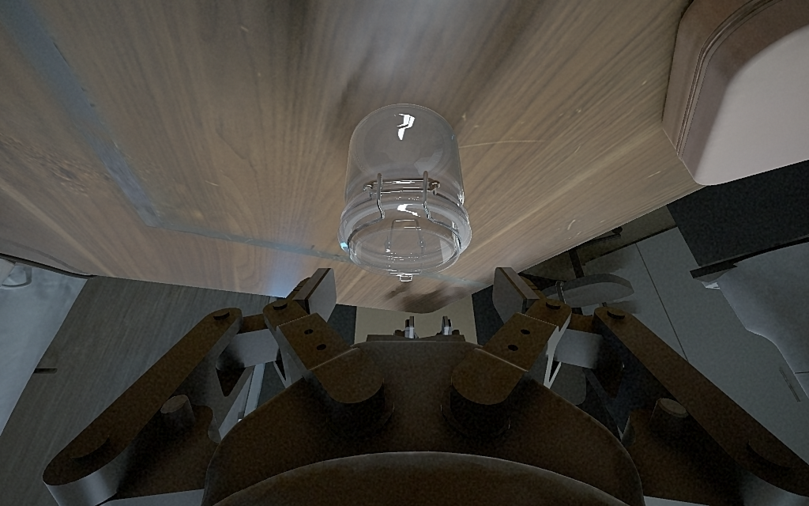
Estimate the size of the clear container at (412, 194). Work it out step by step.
Real span ≈ 11.2 cm
Edges: (384, 106), (411, 280)
Span in the image = √((411 − 384)² + (280 − 106)²) = 176 px
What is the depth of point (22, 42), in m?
0.142
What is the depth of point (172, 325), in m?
1.376
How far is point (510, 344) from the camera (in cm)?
7.2
